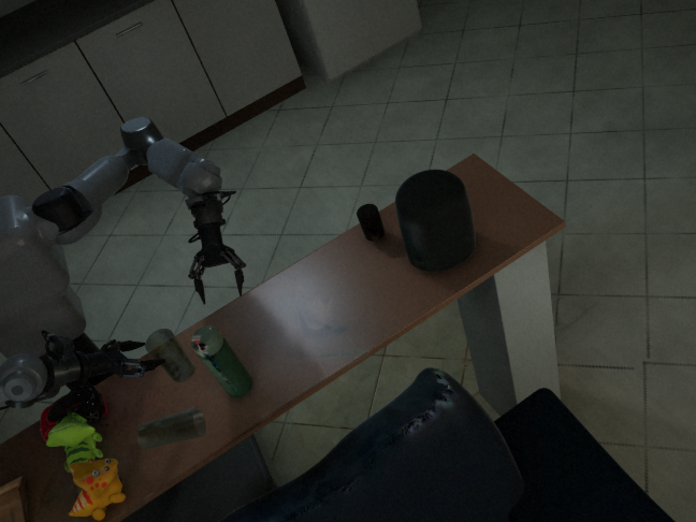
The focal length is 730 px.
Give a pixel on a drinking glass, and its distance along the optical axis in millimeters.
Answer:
[175,358], 1760 millimeters

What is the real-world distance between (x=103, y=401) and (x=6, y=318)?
30.0 cm

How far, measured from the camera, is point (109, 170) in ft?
6.074

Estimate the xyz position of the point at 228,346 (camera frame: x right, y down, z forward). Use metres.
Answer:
(-0.269, 0.193, 1.664)

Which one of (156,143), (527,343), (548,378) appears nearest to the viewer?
(156,143)

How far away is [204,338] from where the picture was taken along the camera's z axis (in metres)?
1.614

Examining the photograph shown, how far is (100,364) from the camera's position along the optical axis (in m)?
1.624

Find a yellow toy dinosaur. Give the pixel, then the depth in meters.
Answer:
(91,474), 1.565 meters

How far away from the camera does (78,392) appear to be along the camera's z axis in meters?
1.792

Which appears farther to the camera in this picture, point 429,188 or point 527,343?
point 527,343

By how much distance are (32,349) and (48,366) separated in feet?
1.177

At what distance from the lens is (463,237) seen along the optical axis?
70.02 inches

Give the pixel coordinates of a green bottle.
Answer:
(231,371)

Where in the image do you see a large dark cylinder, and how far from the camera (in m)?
(436,221), 1.706 m

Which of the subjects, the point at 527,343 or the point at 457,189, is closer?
the point at 457,189

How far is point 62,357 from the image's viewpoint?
60.90 inches

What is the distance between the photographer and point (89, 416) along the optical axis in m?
1.787

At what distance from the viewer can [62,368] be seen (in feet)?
5.099

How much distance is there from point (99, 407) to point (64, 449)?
0.391 feet

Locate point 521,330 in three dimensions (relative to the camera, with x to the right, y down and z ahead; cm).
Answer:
(49.4, 19.7, 206.6)

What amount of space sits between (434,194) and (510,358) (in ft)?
2.165

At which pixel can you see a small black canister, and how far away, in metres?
(368, 222), 1.915 metres

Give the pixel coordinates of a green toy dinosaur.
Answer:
(82,445)
